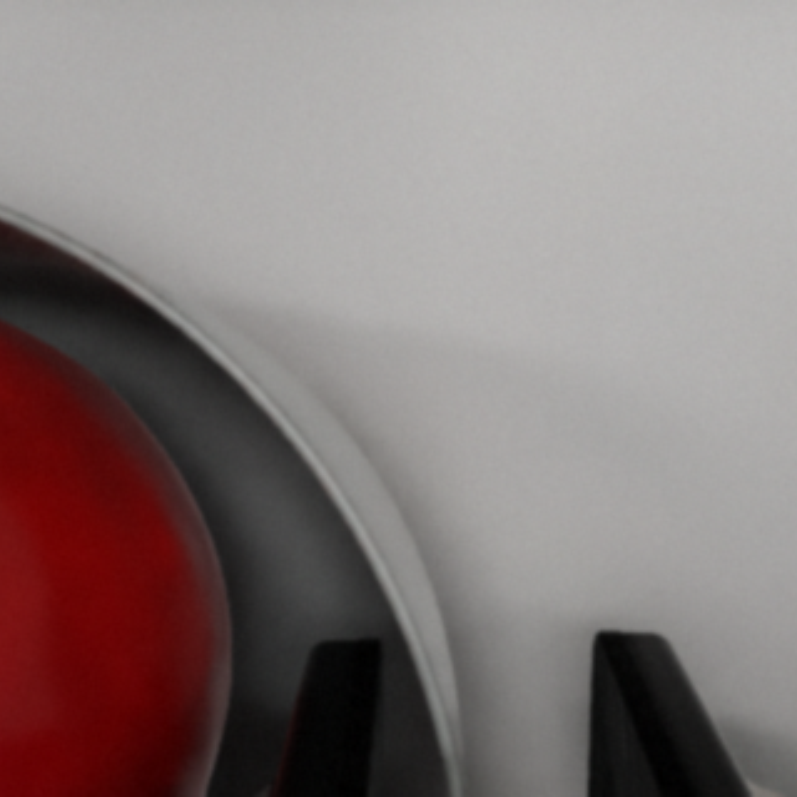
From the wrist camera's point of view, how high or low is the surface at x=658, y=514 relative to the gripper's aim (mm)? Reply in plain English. According to the wrist camera, the surface at x=658, y=514 sits relative to the claw's center line at 14 millimetres up.
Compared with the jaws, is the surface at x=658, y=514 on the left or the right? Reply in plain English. In this image, the surface at x=658, y=514 sits on the gripper's right.
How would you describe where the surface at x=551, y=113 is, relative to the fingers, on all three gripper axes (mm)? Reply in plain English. For the jaws to reach the surface at x=551, y=113, they need to travel 8 millimetres right, 59 millimetres up and 31 millimetres forward.
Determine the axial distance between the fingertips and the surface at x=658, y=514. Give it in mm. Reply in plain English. The remaining forward travel before the fingers are even with the surface at x=658, y=514 is 24 millimetres.
